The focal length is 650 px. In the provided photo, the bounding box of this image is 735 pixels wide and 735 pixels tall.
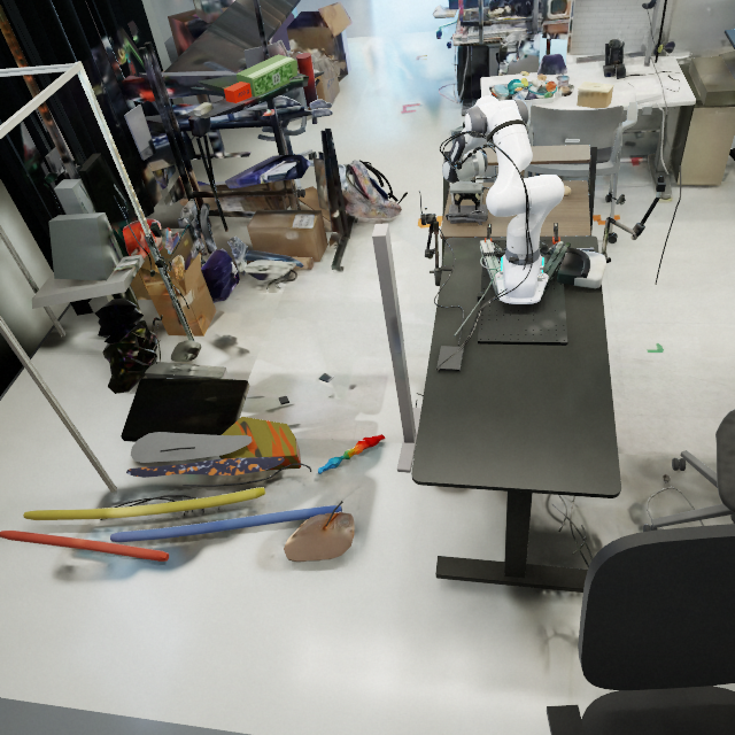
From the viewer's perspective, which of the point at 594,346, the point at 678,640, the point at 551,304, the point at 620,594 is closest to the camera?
the point at 620,594

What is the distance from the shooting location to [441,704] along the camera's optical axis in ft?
7.100

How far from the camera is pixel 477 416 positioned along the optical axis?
2026 mm

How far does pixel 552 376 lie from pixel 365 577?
107.1cm

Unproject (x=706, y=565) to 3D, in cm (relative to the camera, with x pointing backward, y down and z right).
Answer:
(-132.6, 40.1, 68.7)

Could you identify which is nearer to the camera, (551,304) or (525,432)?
(525,432)

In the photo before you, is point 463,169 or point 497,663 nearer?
point 497,663

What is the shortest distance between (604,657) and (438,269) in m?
1.510

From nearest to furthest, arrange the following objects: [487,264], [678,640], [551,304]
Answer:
[678,640], [551,304], [487,264]

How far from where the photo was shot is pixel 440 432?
2.000 m

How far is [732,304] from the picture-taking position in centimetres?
332.4

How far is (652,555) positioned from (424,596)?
50.23 inches

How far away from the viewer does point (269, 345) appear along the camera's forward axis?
3.561m

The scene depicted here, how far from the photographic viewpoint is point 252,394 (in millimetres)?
3308

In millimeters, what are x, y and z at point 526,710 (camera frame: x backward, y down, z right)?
(-2119, 1110, 515)

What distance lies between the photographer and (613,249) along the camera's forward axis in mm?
3768

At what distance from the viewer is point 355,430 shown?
3054mm

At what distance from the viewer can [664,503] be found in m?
2.581

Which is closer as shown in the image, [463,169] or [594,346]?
[594,346]

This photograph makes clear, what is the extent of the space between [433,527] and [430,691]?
2.057 ft

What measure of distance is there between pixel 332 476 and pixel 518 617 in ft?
3.198

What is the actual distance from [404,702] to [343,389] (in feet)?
4.870

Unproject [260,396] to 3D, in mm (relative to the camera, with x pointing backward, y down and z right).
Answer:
(-3289, 147, -540)
